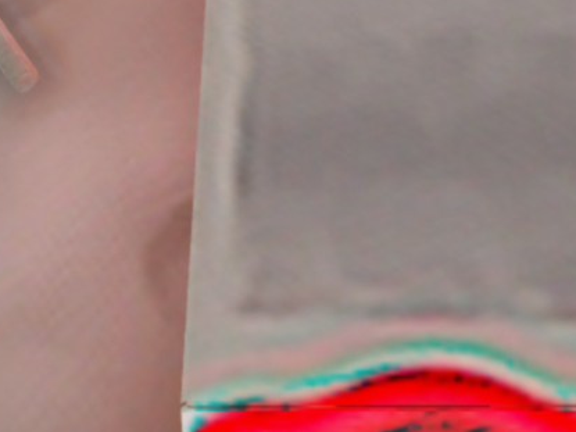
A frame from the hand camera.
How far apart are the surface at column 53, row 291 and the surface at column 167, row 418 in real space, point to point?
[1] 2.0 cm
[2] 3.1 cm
2

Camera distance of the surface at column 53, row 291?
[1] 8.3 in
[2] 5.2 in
1

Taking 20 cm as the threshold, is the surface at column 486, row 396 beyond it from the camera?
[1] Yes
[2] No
2

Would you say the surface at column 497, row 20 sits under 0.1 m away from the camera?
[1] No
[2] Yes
1

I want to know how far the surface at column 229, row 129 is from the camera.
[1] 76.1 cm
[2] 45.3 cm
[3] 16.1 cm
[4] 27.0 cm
3

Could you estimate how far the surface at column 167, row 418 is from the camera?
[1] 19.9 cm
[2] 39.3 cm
1

